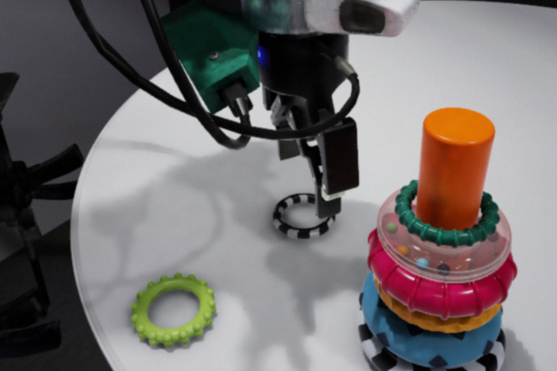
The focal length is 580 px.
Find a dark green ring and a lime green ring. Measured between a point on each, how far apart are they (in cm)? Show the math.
Dark green ring: pixel (433, 235), depth: about 34.6 cm
Lime green ring: pixel (144, 300), depth: about 46.7 cm
Offset in the image plane: about 21.4 cm
Depth offset = 46.7 - 34.6 = 12.1 cm
Total distance = sqrt(offset in the image plane^2 + depth offset^2) = sqrt(21.4^2 + 12.1^2) = 24.6 cm
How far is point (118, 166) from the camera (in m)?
0.647
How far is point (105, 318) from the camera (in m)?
0.468
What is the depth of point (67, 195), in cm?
73.2
